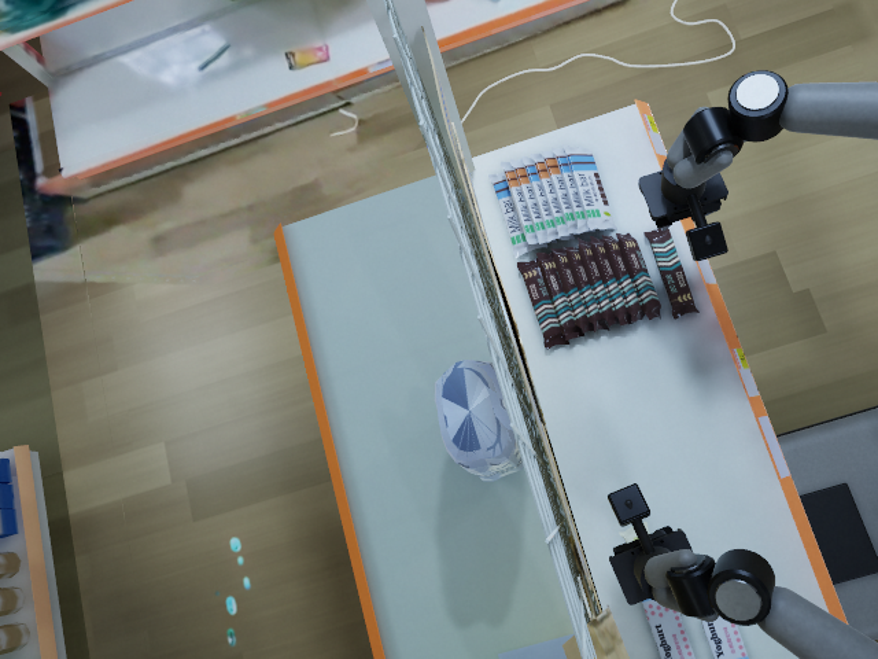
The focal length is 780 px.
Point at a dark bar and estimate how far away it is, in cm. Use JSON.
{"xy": [587, 297], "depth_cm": 119.6}
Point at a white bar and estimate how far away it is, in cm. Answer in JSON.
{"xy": [568, 216], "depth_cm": 122.8}
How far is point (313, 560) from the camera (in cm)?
213.1
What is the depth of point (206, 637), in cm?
213.5
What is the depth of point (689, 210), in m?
1.038
